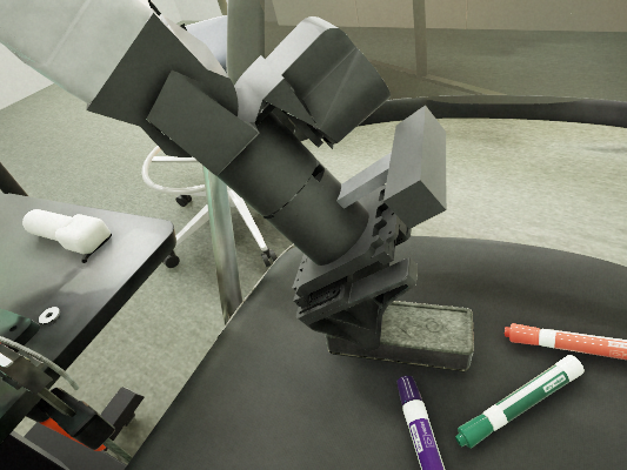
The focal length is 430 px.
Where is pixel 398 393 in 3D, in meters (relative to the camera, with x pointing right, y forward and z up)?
(0.076, 0.384, -0.142)

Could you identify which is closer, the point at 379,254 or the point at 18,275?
the point at 379,254

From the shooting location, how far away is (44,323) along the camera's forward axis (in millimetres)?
383

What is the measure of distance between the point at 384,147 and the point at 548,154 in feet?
2.359

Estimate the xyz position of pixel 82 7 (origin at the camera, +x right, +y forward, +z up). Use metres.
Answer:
(-0.100, 0.191, 0.099)

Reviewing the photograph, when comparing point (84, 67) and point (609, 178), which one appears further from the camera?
point (609, 178)

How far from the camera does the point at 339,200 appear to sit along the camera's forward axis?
0.962ft

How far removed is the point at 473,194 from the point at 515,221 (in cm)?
21.6

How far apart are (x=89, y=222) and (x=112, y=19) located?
29.5cm

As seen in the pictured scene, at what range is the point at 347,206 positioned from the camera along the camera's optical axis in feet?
0.968

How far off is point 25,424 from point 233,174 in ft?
4.996

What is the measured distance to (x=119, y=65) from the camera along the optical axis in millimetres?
205

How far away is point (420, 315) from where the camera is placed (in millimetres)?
382

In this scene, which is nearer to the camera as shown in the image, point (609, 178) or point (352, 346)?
point (352, 346)

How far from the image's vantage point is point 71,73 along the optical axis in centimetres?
20.1

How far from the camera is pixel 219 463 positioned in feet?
1.206

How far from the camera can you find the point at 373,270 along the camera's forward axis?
0.380 m
